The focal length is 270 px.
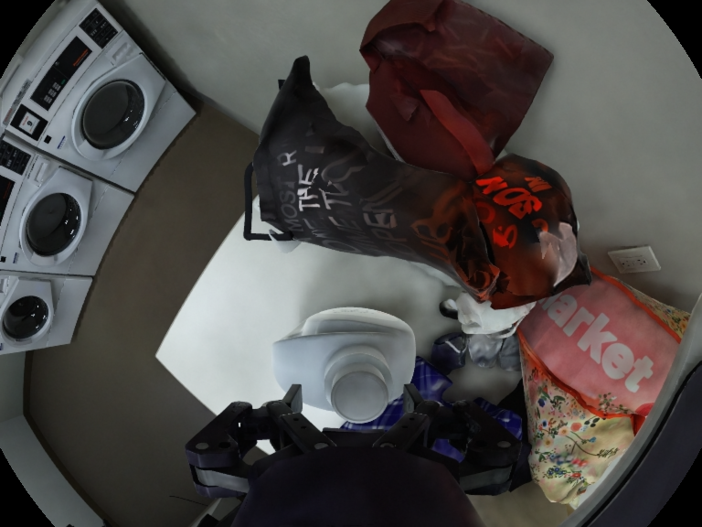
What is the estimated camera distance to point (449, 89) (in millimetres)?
279

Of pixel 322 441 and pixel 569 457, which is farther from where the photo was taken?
pixel 569 457

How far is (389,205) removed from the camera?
0.789 feet

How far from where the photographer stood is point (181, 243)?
1420 millimetres

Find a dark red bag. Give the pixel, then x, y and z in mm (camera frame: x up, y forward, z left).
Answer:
[451, 60], at (251, 258, -124)

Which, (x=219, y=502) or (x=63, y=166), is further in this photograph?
(x=219, y=502)

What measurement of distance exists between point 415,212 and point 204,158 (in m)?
1.680

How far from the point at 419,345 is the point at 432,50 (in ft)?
1.536

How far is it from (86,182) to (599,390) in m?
2.051

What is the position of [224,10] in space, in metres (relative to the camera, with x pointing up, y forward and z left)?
(0.690, 0.458, 0.346)

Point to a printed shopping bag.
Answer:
[312, 188]

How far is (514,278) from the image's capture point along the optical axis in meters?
0.261

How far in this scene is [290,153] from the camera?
27.2cm

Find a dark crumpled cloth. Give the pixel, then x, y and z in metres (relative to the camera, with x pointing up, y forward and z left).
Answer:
[447, 348], at (-0.149, 0.444, -0.169)

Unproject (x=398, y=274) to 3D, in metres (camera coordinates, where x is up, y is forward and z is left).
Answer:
(-0.020, 0.485, -0.084)

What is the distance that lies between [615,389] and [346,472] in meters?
0.441

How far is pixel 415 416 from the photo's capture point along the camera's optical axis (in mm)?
114

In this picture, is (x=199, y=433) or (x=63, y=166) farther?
(x=63, y=166)

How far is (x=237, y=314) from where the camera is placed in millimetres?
479

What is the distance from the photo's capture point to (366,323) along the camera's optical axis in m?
0.274
